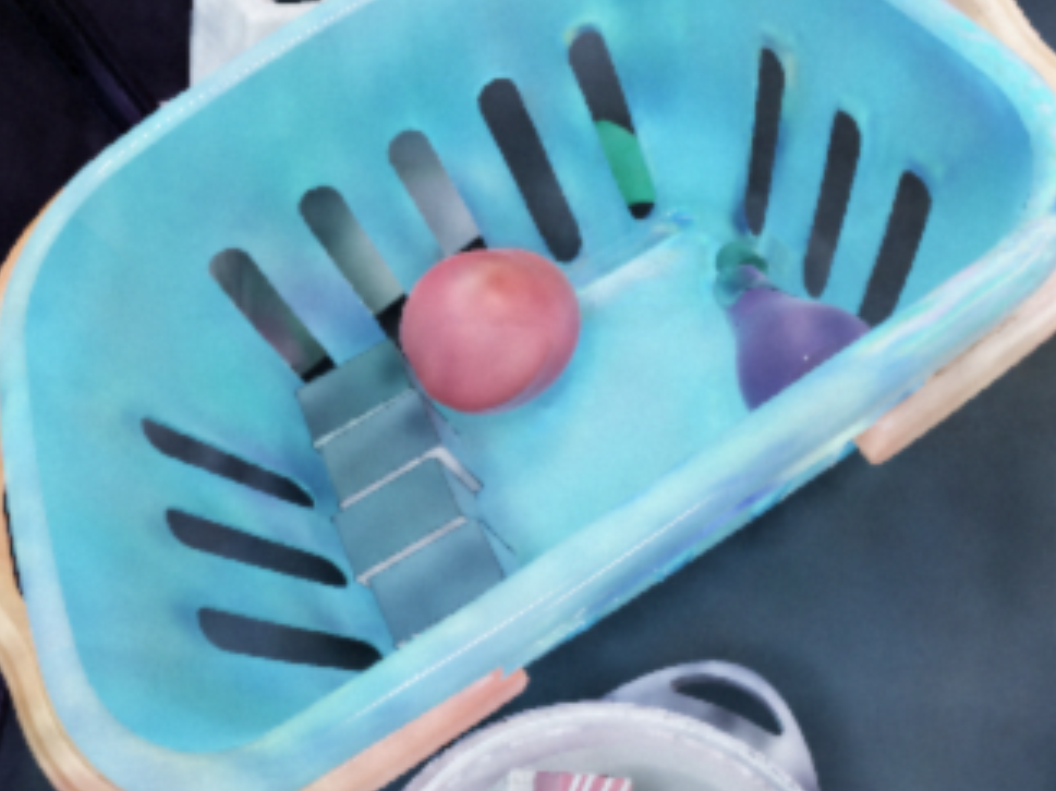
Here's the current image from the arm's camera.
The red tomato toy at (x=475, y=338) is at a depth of 0.259 metres.
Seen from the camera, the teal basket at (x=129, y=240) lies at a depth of 0.219 metres.
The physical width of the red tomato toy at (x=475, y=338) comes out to 0.058 metres.
